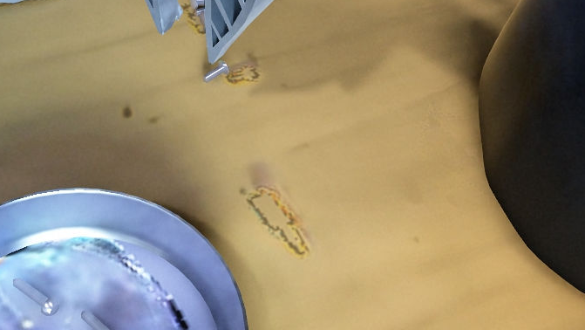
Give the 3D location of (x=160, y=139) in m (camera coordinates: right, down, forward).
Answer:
(-0.043, -0.008, 0.260)

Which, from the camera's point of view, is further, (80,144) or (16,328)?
(80,144)

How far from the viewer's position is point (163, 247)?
0.231 meters

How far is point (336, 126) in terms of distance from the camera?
0.275 m

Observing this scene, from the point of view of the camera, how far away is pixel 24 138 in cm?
25.1

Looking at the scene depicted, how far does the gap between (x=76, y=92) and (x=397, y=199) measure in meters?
0.113

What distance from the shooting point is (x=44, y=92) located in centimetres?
26.3

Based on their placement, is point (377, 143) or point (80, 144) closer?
point (80, 144)

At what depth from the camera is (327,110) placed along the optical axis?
27.9cm

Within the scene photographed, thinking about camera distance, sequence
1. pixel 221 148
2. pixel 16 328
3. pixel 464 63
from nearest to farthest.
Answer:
pixel 16 328, pixel 221 148, pixel 464 63

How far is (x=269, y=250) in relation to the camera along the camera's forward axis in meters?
0.242

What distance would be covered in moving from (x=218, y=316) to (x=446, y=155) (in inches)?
4.04

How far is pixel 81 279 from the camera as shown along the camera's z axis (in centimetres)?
22.3

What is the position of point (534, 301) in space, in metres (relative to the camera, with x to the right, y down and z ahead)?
(0.076, 0.043, 0.247)

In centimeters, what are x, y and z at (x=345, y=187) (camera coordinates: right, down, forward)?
(1.8, 0.7, 26.1)

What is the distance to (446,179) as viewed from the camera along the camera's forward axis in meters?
0.269

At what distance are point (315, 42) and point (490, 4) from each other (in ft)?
0.270

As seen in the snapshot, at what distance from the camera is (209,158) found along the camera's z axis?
0.848ft

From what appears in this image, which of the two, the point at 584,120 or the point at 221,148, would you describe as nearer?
the point at 584,120

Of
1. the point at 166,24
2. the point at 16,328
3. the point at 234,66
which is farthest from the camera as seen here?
the point at 234,66

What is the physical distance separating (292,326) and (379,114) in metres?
0.089

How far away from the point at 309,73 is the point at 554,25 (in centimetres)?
8.7

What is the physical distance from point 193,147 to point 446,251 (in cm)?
8.9
